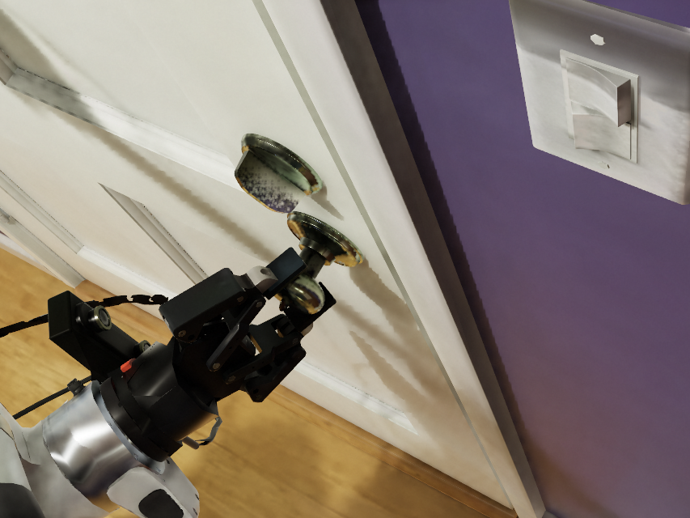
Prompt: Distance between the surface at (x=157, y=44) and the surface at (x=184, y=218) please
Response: roughly 0.389 m

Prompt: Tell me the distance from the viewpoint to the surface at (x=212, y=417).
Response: It's 0.747 m away.

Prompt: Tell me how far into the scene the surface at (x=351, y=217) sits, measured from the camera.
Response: Its depth is about 0.690 m.

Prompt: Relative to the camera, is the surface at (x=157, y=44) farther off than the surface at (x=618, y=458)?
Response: No

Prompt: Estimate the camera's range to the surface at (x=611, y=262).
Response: I'd estimate 0.567 m.

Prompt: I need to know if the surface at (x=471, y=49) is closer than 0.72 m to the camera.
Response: Yes

